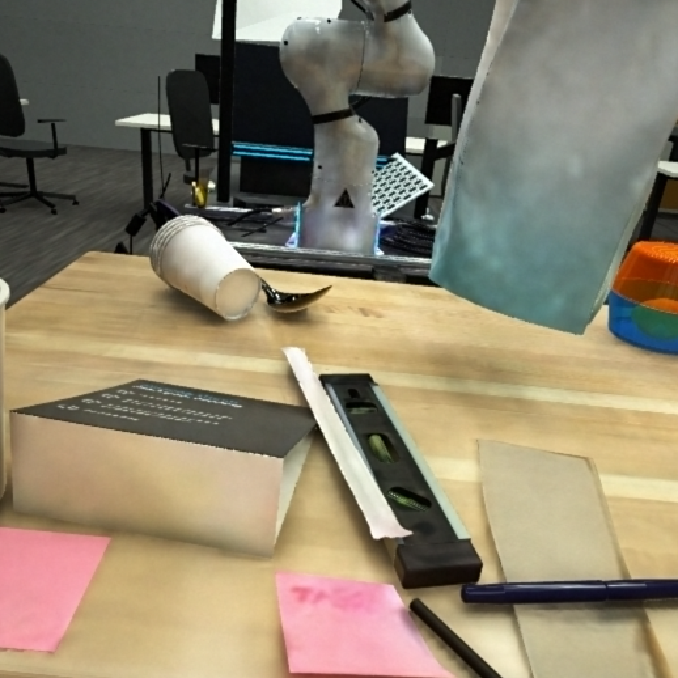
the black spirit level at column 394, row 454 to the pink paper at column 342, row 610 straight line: 13.2 cm
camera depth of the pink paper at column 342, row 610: 31.0 cm
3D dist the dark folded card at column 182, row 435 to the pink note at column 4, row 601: 11.2 cm
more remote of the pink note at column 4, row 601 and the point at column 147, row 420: The point at column 147, row 420
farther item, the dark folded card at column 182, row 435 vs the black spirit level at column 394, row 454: The black spirit level
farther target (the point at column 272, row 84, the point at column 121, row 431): The point at column 272, row 84
